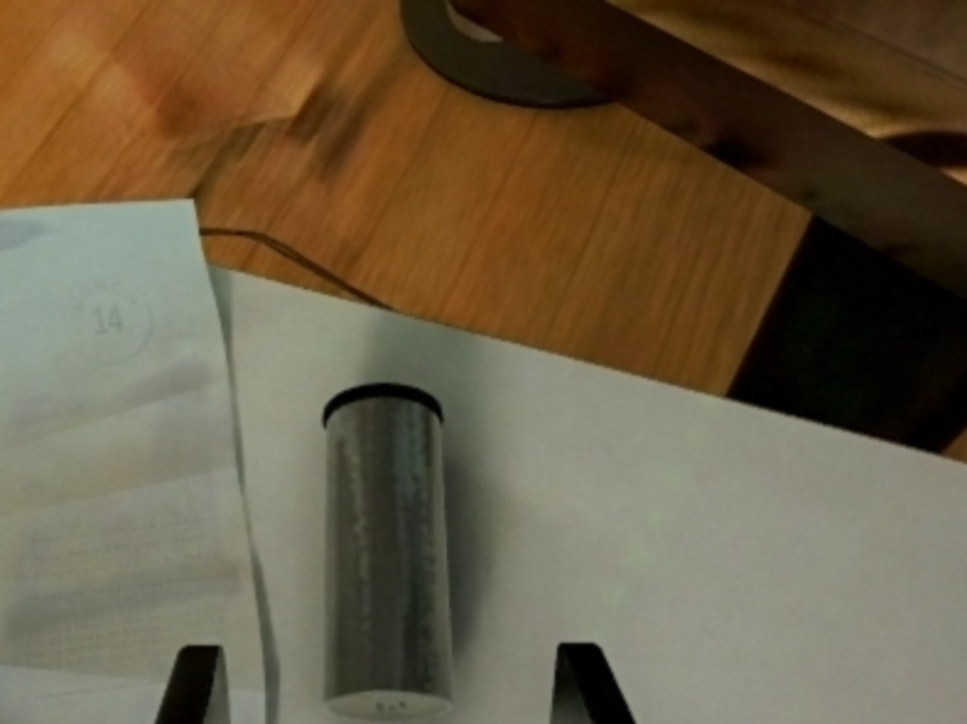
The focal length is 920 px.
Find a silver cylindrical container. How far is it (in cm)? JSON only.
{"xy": [366, 504], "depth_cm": 22.9}
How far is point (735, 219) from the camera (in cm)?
117.2
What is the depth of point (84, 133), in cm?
136.7
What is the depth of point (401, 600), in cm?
21.7
